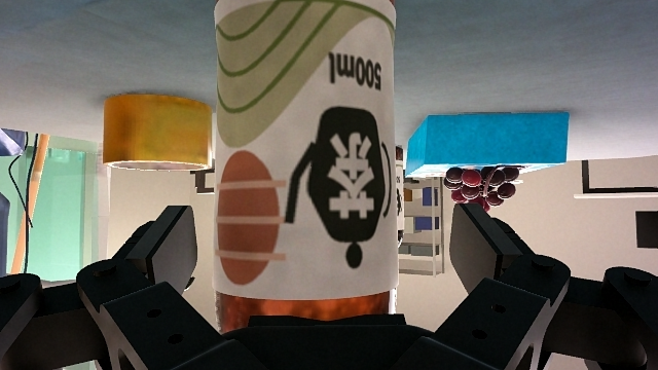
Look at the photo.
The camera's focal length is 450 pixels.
Question: Horizontally speaking, is the yellow tape roll at pixel (126, 130) right of the tool tip?
A) No
B) Yes
Answer: A)

Question: How far must the arm move sideways so the gripper is aligned with the dark red grapes at pixel (477, 184)?
A) right by 15.3 centimeters
B) left by 15.3 centimeters
Answer: A)

Question: Could you work out how far sideways the hand has to go to line up with the spot at (172, 14)?
A) left by 7.2 centimeters
B) right by 7.2 centimeters
Answer: A)

Question: Is the gripper's aim off the spot at (187, 31) by no more than 4 centimeters?
A) No
B) Yes
Answer: A)

